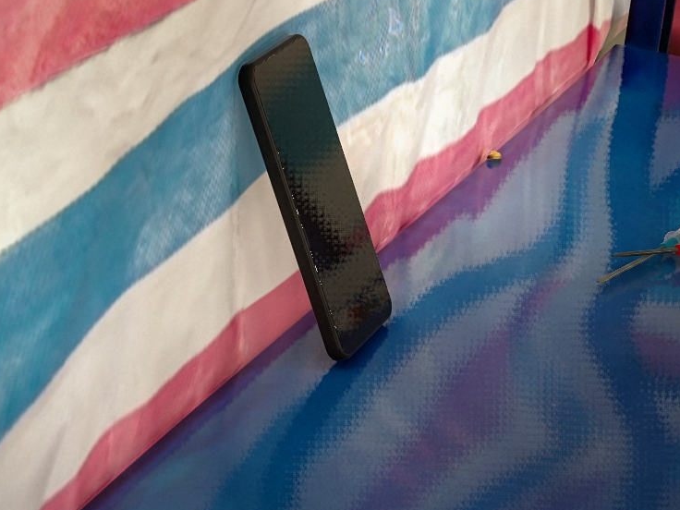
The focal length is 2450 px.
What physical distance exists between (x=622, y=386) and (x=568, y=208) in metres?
0.259

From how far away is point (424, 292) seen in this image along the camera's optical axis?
139.2 centimetres

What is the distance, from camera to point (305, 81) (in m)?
1.303

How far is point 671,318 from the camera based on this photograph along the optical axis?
4.554ft

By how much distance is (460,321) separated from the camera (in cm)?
135.8

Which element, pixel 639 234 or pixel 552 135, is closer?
pixel 639 234

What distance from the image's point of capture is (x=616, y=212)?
5.040 ft

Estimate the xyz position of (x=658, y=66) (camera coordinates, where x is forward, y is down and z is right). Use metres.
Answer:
(1.828, -0.140, 0.238)

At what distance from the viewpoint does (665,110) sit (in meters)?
1.734

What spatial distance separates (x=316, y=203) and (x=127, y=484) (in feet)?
0.698

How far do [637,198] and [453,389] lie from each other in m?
0.334

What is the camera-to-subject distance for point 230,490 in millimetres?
1152

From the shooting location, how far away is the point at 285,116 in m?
1.275

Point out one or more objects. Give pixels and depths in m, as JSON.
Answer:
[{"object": "red collared clear screwdriver", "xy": [678, 250], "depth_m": 1.462}, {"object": "black phone", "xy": [346, 254], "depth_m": 1.308}]

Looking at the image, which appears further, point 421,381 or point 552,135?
point 552,135

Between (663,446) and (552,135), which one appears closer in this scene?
(663,446)

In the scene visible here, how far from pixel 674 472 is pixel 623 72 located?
0.647m

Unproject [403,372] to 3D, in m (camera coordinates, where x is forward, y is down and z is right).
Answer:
(1.290, 0.062, 0.033)
